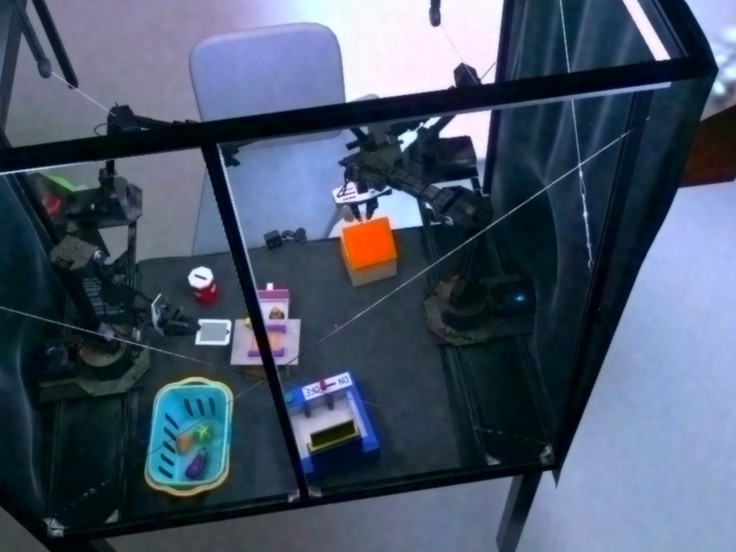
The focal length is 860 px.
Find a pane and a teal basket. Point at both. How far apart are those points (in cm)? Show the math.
Pane: at (206, 336), depth ≈ 215.3 cm
Teal basket: at (178, 391), depth ≈ 209.8 cm
Difference in the image plane ≈ 13.9 cm
Depth difference = 215.3 - 209.8 = 5.5 cm
Distance = sqrt(difference in the image plane^2 + depth difference^2) = sqrt(13.9^2 + 5.5^2) = 14.9 cm
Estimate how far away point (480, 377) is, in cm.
220.5
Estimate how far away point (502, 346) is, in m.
2.25
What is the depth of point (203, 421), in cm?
216.9
